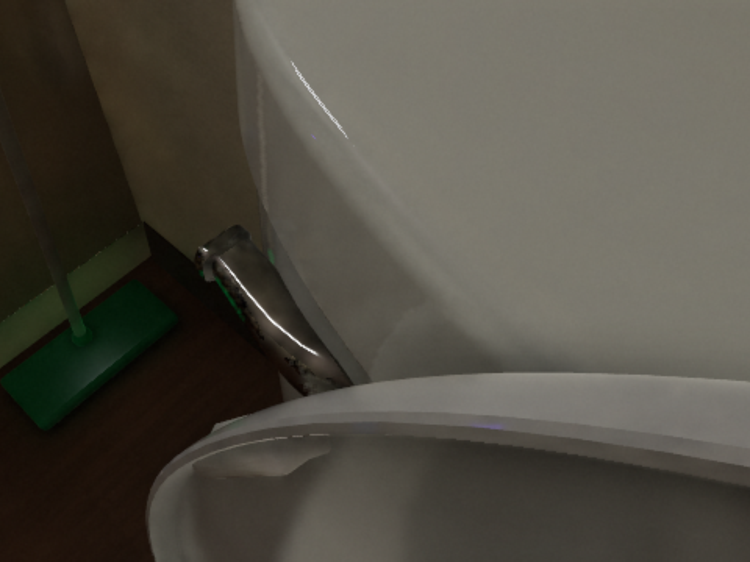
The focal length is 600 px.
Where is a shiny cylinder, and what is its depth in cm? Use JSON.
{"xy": [275, 327], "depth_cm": 13.7}
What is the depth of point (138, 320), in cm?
93.3
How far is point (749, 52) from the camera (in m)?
0.101
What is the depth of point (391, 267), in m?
0.085
